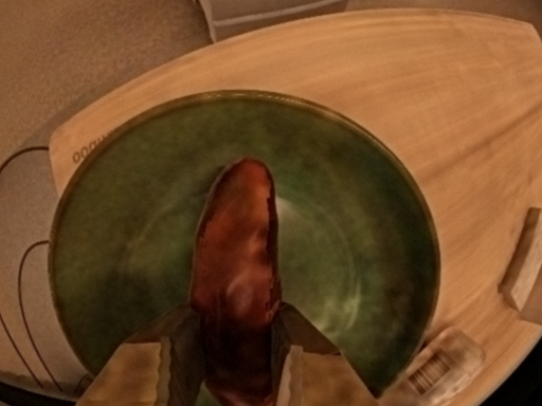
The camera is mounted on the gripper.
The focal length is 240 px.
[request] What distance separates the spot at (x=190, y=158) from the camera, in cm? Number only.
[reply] 11.6
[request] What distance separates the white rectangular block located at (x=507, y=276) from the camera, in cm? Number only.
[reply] 17.1
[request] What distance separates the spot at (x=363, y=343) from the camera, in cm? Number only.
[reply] 12.9
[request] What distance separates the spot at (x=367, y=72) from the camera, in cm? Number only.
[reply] 14.7
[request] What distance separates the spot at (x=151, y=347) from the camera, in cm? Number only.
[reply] 5.7
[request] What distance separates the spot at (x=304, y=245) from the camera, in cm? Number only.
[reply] 13.9
